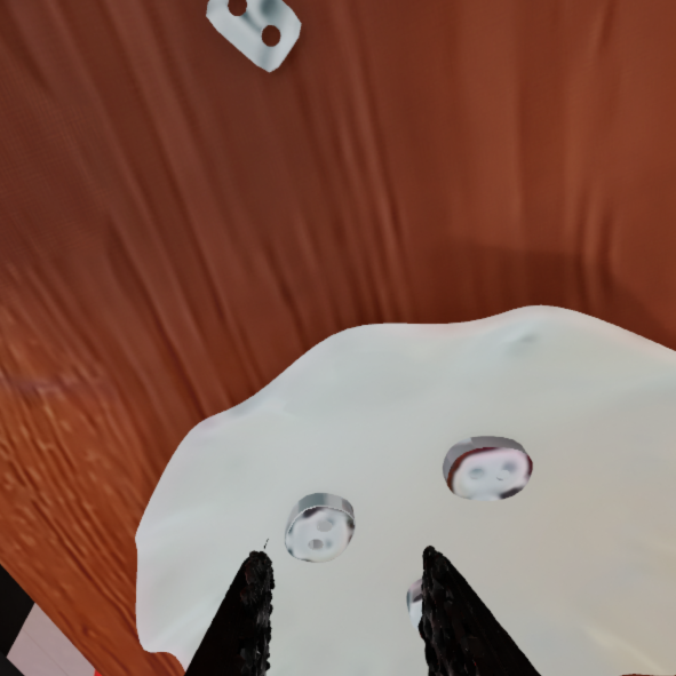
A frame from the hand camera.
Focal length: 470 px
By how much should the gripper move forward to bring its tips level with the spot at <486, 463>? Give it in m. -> The spot at <486, 463> lies ahead of the gripper tips, along the gripper axis, by 0.043 metres.
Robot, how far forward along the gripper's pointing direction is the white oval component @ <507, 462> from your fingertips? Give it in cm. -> In the pointing direction, the distance still to close between the jaws and the white oval component @ <507, 462> is 4.3 centimetres.
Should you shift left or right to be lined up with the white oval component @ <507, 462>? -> The side of the gripper that the white oval component @ <507, 462> is on is the right.
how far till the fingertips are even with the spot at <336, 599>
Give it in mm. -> In the pointing direction, the distance still to close between the jaws and the spot at <336, 599> is 45 millimetres.
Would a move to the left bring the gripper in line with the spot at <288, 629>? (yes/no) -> Yes.
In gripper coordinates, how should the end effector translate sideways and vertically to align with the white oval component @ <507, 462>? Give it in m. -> The sideways and vertical offset from the gripper's axis to the white oval component @ <507, 462> is 0.053 metres right and 0.010 metres down.
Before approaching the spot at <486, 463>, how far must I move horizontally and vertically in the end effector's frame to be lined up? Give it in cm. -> The sideways and vertical offset from the gripper's axis to the spot at <486, 463> is 4.7 centimetres right and 1.0 centimetres down.
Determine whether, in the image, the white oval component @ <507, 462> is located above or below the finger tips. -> In the image, the white oval component @ <507, 462> is above the finger tips.
